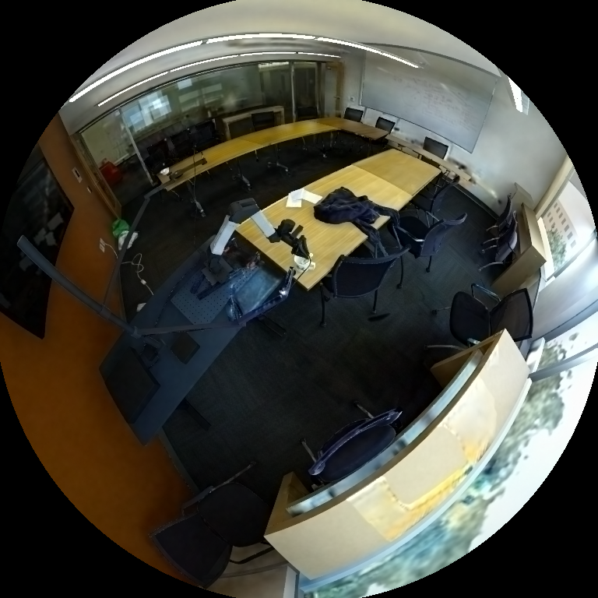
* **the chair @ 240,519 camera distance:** 0.7 m
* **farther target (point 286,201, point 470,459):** point 286,201
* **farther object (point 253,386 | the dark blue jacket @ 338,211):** point 253,386
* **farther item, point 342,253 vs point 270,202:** point 270,202
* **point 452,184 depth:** 1.6 m
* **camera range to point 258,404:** 1.5 m
